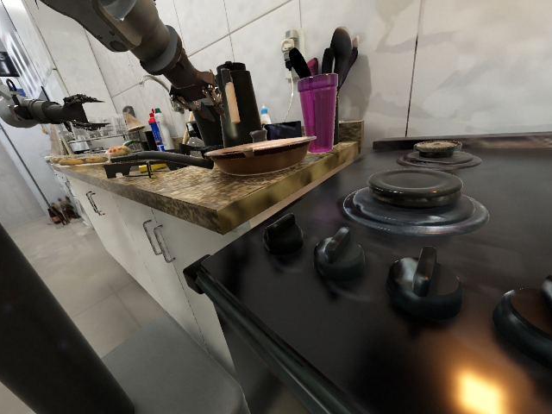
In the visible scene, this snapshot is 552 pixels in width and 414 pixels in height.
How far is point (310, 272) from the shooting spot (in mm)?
190

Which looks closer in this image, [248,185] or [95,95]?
[248,185]

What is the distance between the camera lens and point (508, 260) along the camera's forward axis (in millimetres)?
174

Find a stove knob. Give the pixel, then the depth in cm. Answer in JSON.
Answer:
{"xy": [334, 250], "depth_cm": 17.0}

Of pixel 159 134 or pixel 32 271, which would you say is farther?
pixel 159 134

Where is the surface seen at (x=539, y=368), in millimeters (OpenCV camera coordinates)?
(132, 81, 107)

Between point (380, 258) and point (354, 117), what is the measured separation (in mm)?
605

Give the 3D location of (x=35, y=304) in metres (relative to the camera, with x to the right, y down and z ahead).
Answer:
(-0.482, 0.196, 0.417)

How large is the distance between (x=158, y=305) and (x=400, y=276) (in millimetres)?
1577

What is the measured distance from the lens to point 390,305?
0.150 metres

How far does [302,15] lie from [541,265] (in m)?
0.818

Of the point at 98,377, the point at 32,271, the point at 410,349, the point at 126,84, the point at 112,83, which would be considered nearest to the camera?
the point at 410,349

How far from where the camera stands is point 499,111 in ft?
1.584

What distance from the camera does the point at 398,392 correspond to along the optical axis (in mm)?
105

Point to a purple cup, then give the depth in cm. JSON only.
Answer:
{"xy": [318, 102], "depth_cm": 52.0}

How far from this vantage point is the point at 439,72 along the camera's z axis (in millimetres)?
519

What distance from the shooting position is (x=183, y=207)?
14.50 inches

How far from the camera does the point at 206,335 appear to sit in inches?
32.07

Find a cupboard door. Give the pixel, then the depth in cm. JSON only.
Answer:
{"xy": [127, 241], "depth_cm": 108.9}

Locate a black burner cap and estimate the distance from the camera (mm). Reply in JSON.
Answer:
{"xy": [398, 184], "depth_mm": 260}

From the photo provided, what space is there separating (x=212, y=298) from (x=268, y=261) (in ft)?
0.201
